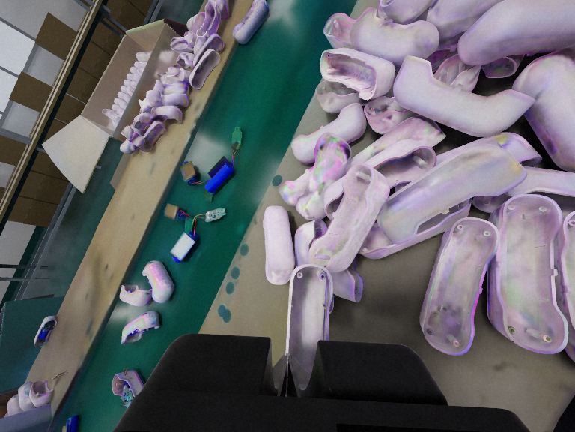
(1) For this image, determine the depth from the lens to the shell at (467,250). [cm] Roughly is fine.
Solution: About 17 cm.
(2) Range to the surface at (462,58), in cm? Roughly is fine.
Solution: About 17 cm.
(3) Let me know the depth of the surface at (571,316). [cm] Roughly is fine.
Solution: About 12 cm.
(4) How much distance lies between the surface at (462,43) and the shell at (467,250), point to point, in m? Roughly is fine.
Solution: About 0.16 m.
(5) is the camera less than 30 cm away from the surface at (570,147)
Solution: Yes.
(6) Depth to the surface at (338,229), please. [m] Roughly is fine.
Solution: About 0.19 m.
